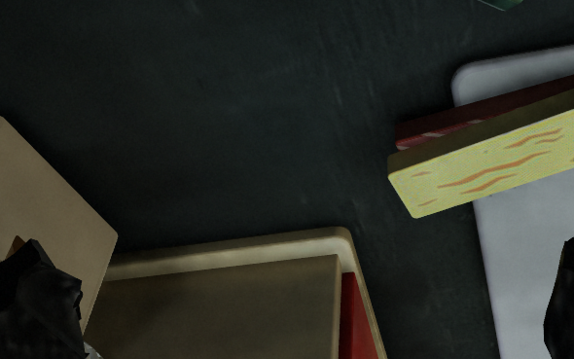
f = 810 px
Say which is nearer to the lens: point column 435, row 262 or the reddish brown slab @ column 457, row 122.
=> The reddish brown slab @ column 457, row 122
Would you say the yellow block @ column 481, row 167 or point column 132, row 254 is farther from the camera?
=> Point column 132, row 254
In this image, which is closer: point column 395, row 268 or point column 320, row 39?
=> Point column 320, row 39
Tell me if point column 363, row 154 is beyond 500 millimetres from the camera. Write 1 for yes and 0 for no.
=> 0
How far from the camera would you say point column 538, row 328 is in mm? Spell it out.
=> Three hundred seventy-one millimetres
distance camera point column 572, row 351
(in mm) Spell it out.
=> Eighty-three millimetres
